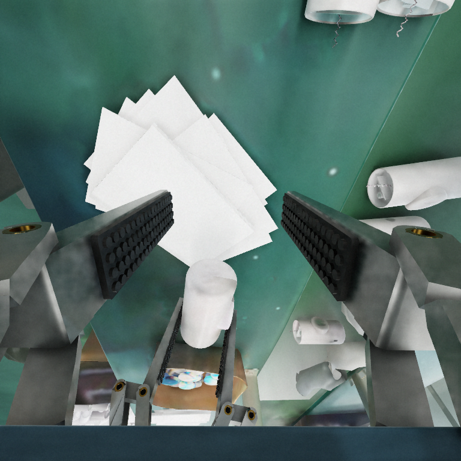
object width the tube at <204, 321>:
0.05 meters
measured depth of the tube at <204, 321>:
0.19 meters
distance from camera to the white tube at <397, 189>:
0.22 meters
